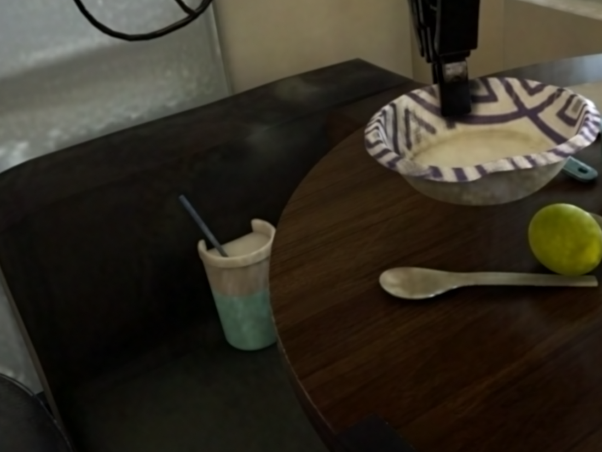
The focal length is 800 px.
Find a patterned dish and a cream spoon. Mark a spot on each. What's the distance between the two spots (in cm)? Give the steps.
Patterned dish: at (464, 162), depth: about 55.0 cm
Cream spoon: at (422, 287), depth: about 56.2 cm
Difference in the image plane: about 9.1 cm
Depth difference = 56.2 - 55.0 = 1.2 cm
Distance = sqrt(difference in the image plane^2 + depth difference^2) = sqrt(9.1^2 + 1.2^2) = 9.2 cm
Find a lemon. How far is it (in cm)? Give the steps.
Pixel: (561, 250)
Edges: (538, 211), (594, 267)
Size in the image = sqrt((594 - 538)^2 + (267 - 211)^2) = 79 px
True size: about 5.6 cm
Distance = focal length * true size / size in the image = 800 * 5.6 / 79 = 56.7 cm
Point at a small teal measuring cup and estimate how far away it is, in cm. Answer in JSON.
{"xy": [588, 173], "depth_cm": 67.0}
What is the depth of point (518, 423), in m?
0.45
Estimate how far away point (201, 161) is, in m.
1.57
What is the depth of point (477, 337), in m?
0.51
